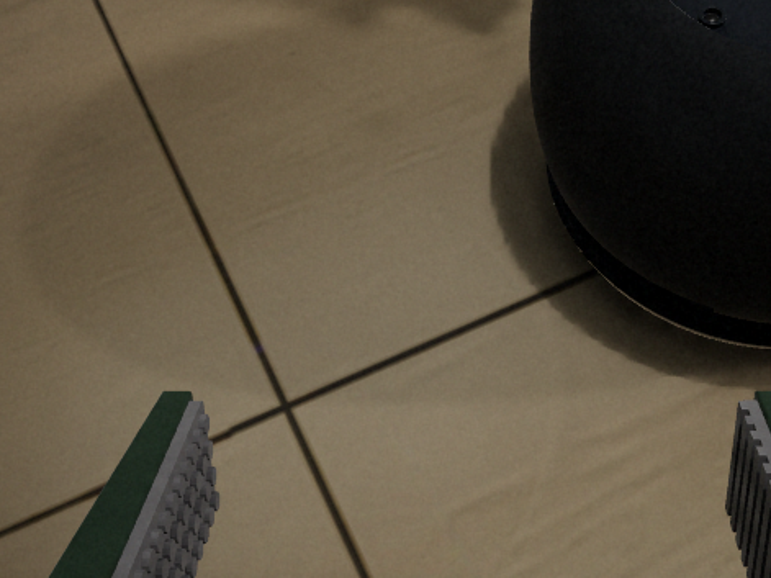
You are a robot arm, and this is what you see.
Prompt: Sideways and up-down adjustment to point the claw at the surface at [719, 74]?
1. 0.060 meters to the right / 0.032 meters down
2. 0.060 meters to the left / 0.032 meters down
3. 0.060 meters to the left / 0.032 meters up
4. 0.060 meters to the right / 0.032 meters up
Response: 4.

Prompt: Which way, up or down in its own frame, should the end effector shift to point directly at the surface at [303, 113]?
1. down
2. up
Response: 1.

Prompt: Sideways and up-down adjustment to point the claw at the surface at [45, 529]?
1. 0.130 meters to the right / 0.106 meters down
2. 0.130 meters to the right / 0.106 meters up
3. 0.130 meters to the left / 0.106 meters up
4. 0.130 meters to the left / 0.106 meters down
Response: 4.

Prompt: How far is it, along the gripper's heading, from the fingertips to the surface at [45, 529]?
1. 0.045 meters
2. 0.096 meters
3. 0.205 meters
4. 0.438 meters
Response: 2.

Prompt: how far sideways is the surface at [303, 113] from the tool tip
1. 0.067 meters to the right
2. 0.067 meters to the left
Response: 2.

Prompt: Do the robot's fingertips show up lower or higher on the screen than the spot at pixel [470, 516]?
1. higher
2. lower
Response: 1.

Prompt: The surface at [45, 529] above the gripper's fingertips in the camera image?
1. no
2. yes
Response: 1.

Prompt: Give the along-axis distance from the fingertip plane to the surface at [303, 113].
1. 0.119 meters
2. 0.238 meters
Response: 2.

